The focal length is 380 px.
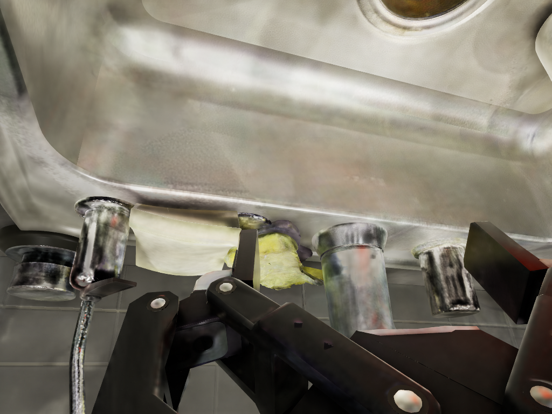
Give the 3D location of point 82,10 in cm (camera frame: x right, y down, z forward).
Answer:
(-12.9, -13.1, 25.3)

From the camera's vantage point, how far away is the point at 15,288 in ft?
0.972

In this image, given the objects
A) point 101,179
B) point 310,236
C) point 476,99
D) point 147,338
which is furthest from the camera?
point 476,99

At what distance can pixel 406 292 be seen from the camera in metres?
0.480

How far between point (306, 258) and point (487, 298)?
30.2 cm

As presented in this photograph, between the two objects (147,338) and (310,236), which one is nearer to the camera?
(147,338)

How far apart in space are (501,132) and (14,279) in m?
0.477

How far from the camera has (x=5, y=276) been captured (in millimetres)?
352

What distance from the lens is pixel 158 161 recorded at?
0.892 ft

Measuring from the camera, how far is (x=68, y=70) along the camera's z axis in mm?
242

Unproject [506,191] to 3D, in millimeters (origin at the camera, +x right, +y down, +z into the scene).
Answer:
(230, -16, 380)

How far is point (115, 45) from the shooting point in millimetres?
286

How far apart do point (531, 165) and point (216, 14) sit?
35.5 centimetres

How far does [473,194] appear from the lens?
1.186ft

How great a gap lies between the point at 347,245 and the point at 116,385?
0.820 ft

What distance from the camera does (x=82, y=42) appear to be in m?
0.262

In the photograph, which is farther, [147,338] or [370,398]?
[147,338]

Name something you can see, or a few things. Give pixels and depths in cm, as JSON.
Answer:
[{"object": "cream rectangular block", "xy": [186, 248], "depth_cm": 27.1}, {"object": "yellow green sponge", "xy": [277, 239], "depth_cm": 30.2}]
